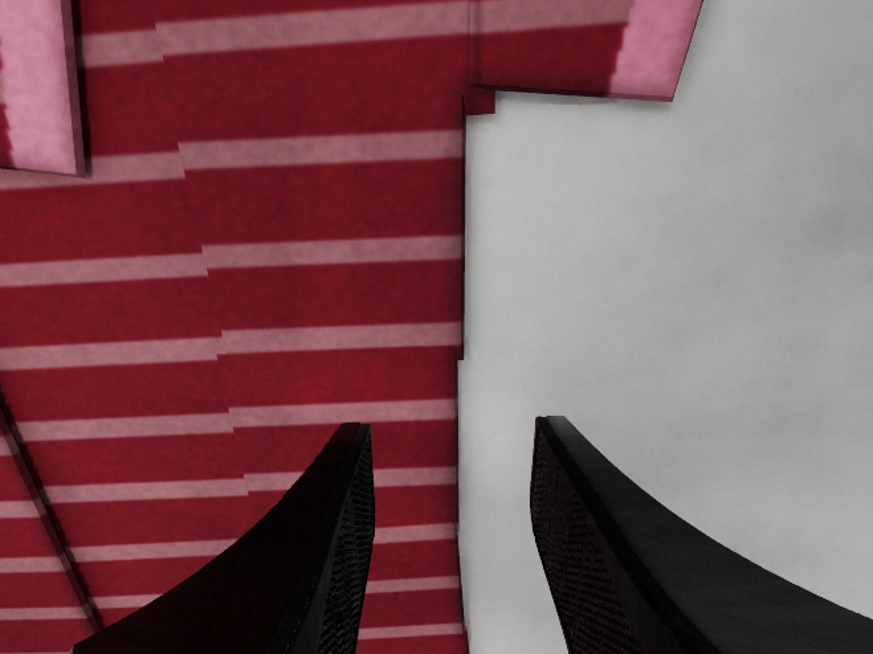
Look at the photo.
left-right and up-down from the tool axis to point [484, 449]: Right: 16 millimeters, down: 40 millimeters.
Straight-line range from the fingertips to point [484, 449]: 71 millimeters.
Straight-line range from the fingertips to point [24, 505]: 158 millimeters.
